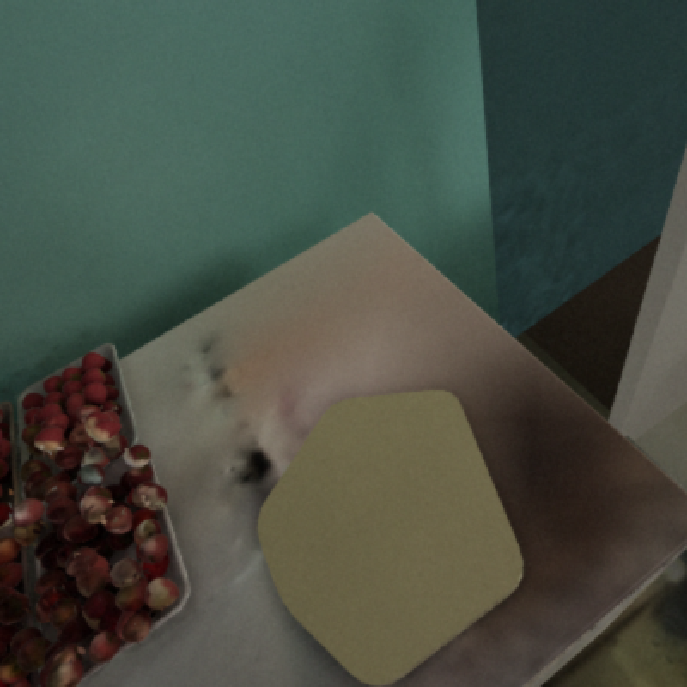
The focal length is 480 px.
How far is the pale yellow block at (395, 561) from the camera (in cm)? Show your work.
Physical size: about 27.2 cm
Opposite edges: (331, 406), (433, 653)
Apparent size = sqrt((433 - 331)^2 + (653 - 406)^2) = 267 px
Depth = focal length * physical size / apparent size = 480 * 27.2 / 267 = 48.9 cm
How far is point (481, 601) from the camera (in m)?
0.425
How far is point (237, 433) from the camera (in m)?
0.611
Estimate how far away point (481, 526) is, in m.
0.463
